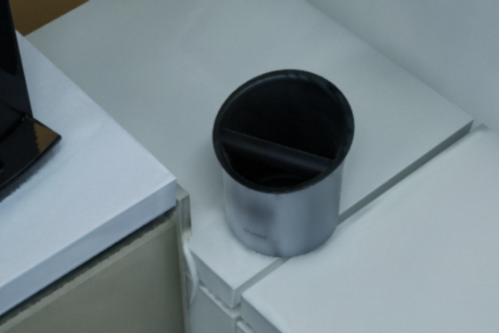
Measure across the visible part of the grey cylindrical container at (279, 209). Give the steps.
True size ≈ 14.3 cm
Edge pixels: (226, 214), (339, 205)
Size in pixels = √((339 - 226)² + (214 - 205)²) = 113 px
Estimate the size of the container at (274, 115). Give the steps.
True size ≈ 17.6 cm
Edge pixels: (234, 180), (332, 82)
Size in pixels = √((332 - 234)² + (180 - 82)²) = 139 px
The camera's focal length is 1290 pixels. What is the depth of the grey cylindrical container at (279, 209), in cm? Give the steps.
Depth = focal length · true size / size in pixels = 1290 · 14.3 / 113 = 163.2 cm
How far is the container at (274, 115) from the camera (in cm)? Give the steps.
Depth = focal length · true size / size in pixels = 1290 · 17.6 / 139 = 163.3 cm
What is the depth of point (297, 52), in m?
1.897
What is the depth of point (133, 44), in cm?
192.3
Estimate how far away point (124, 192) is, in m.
1.546
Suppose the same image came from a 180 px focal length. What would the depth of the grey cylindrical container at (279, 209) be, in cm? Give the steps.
Depth = focal length · true size / size in pixels = 180 · 14.3 / 113 = 22.8 cm
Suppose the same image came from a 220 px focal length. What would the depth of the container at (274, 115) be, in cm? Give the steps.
Depth = focal length · true size / size in pixels = 220 · 17.6 / 139 = 27.9 cm
